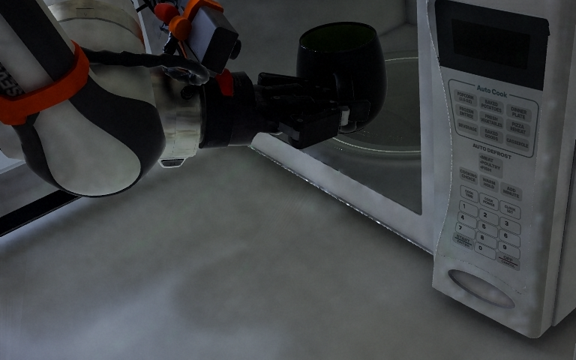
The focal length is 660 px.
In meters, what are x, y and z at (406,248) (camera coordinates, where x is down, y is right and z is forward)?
(0.070, 0.121, 0.674)

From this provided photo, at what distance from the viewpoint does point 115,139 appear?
456mm

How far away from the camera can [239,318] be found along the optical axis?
0.62 metres

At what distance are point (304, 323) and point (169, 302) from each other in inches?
5.53

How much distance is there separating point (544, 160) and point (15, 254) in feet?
1.90

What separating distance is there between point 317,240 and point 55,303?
277mm

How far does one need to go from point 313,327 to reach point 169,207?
0.27 m

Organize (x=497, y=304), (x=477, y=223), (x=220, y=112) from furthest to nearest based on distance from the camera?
1. (x=220, y=112)
2. (x=497, y=304)
3. (x=477, y=223)

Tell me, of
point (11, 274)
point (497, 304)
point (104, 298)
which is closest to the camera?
point (497, 304)

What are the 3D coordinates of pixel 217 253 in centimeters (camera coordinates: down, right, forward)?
(7.9, -7.6, 70.6)

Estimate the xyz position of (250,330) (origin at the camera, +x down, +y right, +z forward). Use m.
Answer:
(0.138, -0.034, 0.608)

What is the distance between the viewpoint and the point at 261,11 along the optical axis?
2.792 ft

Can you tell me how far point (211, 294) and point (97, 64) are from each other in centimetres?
27.5

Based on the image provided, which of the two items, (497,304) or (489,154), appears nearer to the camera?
(489,154)

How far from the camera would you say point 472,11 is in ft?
1.41

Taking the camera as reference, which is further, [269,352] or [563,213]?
[269,352]

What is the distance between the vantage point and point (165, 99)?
59.1 cm

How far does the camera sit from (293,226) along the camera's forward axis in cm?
72.8

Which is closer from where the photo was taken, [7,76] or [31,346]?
[7,76]

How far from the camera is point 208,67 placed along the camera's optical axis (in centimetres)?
56.4

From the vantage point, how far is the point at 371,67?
0.72 metres

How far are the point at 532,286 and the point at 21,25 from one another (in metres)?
0.40

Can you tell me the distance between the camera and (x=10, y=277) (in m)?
0.72
